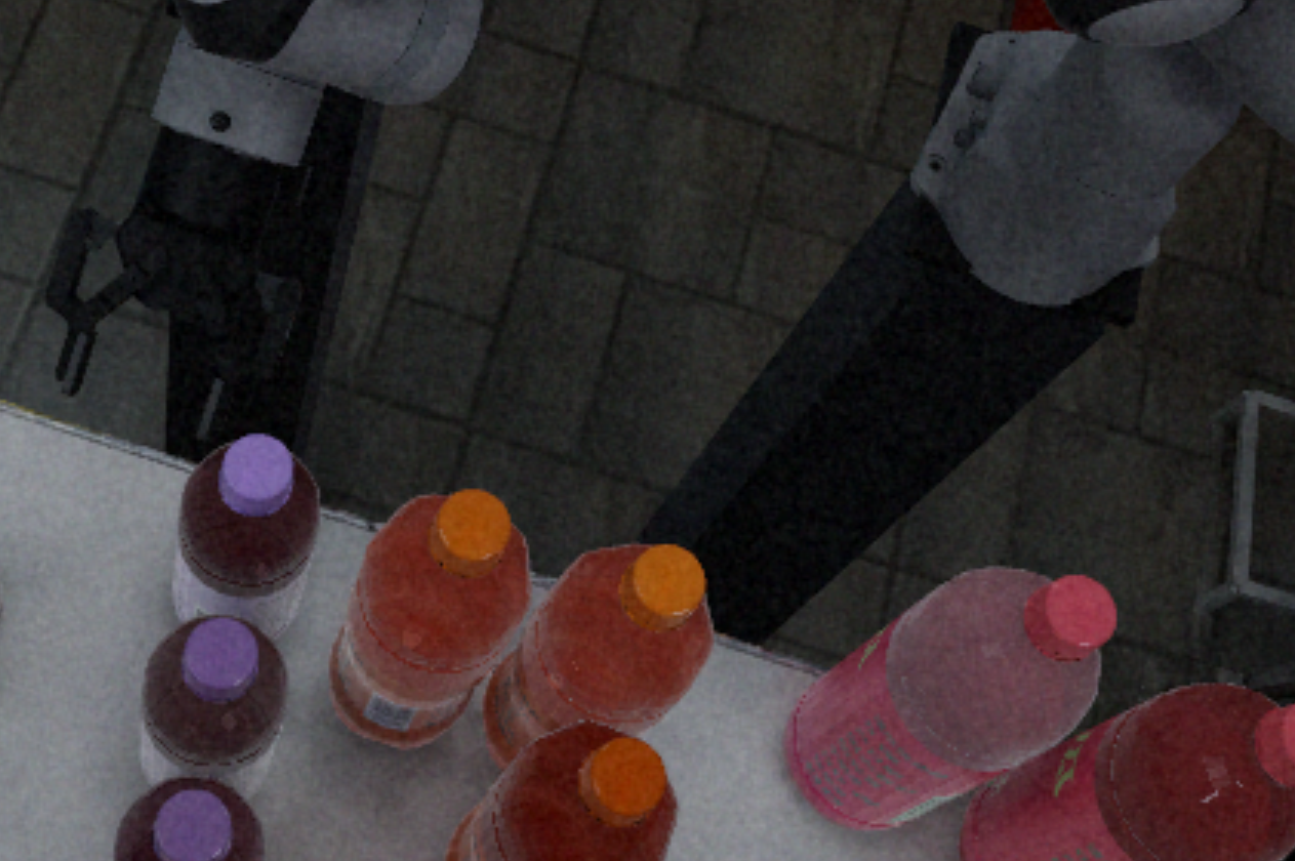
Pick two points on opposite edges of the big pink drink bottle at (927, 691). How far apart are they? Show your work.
Physical size ≈ 8.0 cm
Edge pixels: (883, 627), (988, 780)
Apparent size = √((988 - 883)² + (780 - 627)²) = 186 px
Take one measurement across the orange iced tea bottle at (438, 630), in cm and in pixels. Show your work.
Physical size ≈ 7.2 cm
Edge pixels: (350, 592), (501, 657)
Apparent size = √((501 - 350)² + (657 - 592)²) = 164 px
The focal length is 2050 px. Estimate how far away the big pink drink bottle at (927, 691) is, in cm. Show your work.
Distance from the camera = focal length · physical size / apparent size = 2050 · 8.0 / 186 = 88.2 cm
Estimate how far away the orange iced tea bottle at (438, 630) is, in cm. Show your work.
Distance from the camera = focal length · physical size / apparent size = 2050 · 7.2 / 164 = 90.0 cm
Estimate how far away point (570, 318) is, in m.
2.827
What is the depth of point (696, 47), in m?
3.037
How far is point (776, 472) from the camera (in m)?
1.857
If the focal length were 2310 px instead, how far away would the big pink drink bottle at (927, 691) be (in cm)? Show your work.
Distance from the camera = focal length · physical size / apparent size = 2310 · 8.0 / 186 = 99.4 cm
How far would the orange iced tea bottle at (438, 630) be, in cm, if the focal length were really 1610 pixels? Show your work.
Distance from the camera = focal length · physical size / apparent size = 1610 · 7.2 / 164 = 70.7 cm
